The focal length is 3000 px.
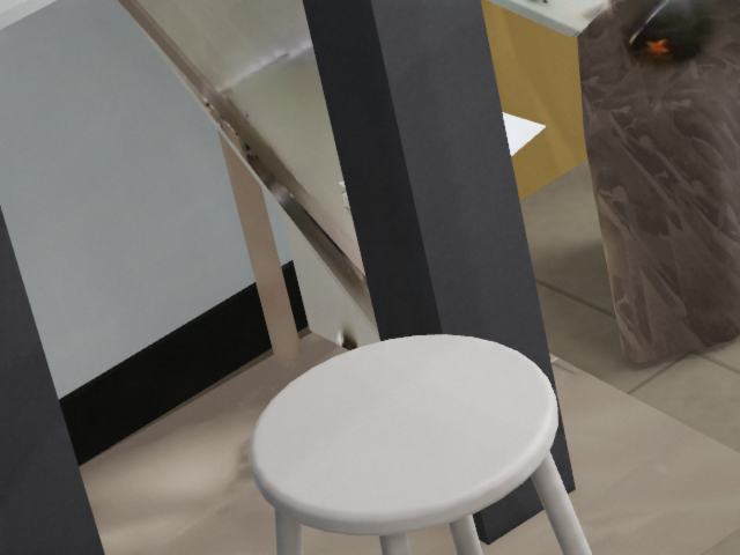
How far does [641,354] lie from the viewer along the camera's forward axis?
12.606 feet

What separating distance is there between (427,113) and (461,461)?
1.638 feet

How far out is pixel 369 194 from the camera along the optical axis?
3425mm

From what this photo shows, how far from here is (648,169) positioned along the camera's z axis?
3.706m

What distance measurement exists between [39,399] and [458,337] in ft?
1.456

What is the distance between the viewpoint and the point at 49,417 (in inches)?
123.42

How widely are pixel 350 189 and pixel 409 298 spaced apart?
0.472ft

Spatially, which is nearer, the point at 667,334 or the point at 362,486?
the point at 362,486

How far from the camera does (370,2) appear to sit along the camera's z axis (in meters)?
3.218

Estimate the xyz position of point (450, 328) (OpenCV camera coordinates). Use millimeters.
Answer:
(92, 59, 3444)

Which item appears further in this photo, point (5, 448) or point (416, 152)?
point (416, 152)

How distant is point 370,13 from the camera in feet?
10.592

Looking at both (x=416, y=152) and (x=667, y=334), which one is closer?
(x=416, y=152)

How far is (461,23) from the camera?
3.304 metres

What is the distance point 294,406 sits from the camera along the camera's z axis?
3116 millimetres

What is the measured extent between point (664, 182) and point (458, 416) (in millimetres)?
775

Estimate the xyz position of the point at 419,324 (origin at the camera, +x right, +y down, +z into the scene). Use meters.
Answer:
(0.057, 0.054, 3.475)

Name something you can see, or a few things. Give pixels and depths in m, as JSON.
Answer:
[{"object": "stool", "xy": [423, 431], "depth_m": 3.032}]
